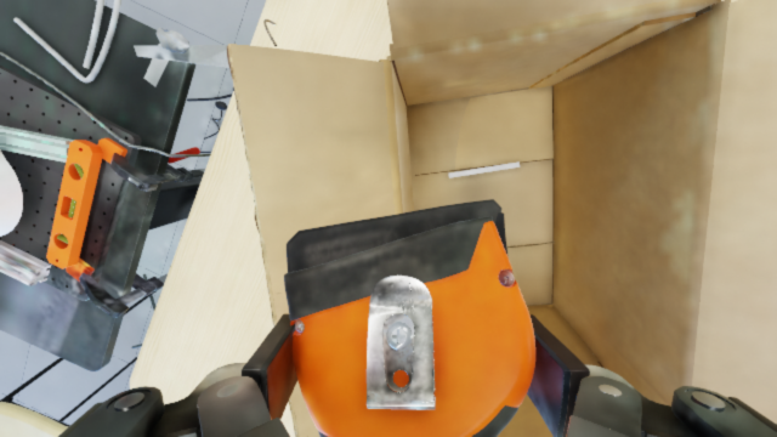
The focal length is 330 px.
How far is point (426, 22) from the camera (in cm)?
19.8
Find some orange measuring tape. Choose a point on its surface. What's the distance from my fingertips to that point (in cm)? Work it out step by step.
Where the fingertips would meet: pixel (406, 322), depth ≈ 13.5 cm
Orange measuring tape: pixel (424, 334), depth ≈ 9.6 cm
Ahead = object depth - fingertip depth = 9.6 - 13.5 = -3.9 cm
Right of the fingertips ≈ 0.3 cm
Down from the fingertips ≈ -0.9 cm
Distance = sqrt(ahead^2 + right^2 + down^2) = sqrt((-3.9)^2 + 0.3^2 + (-0.9)^2) = 4.0 cm
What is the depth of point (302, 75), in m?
0.185
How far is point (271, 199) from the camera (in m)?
0.183
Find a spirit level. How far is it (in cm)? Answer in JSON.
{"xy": [80, 174], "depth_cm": 47.2}
